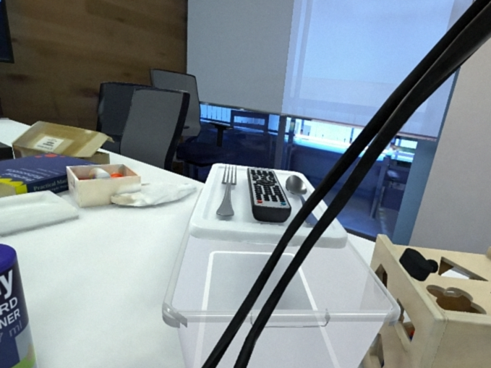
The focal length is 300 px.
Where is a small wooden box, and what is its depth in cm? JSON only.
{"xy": [118, 186], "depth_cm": 68.6}
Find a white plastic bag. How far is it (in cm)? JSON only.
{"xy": [139, 199], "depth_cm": 68.1}
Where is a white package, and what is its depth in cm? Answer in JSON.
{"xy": [29, 209], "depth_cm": 54.6}
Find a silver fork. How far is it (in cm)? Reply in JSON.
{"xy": [222, 210], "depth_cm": 38.4}
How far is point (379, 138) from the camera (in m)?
0.106
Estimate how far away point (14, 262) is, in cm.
23.0
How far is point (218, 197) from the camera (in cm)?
45.1
